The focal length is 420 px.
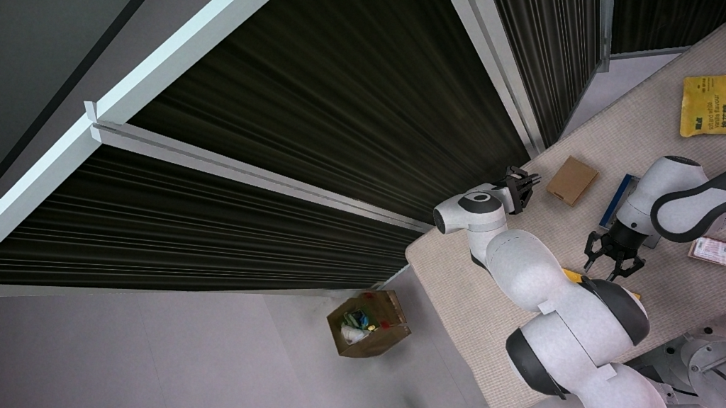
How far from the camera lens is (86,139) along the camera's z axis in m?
0.56

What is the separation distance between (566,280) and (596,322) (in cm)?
7.9

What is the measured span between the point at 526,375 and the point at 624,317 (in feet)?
0.55

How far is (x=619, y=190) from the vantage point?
3.727ft

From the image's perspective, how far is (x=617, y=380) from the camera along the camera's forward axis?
24.32 inches

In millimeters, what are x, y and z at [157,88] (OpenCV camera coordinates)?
(-258, -146, 531)

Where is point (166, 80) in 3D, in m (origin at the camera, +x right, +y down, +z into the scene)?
(-0.244, -0.154, 0.526)

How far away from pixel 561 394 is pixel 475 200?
469mm

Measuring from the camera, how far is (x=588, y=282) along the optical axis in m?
0.66

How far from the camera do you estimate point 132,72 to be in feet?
1.71

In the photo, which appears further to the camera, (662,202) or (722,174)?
(662,202)

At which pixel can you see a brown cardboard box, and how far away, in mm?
[576, 171], 1169 mm

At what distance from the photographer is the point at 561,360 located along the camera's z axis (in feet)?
2.07

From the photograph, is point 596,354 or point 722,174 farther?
point 722,174

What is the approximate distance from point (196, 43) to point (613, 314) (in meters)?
0.68

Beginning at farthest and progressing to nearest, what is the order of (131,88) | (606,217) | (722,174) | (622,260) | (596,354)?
(606,217)
(622,260)
(722,174)
(596,354)
(131,88)

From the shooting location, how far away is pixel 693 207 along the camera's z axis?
2.608 ft

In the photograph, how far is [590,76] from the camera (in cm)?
161.0
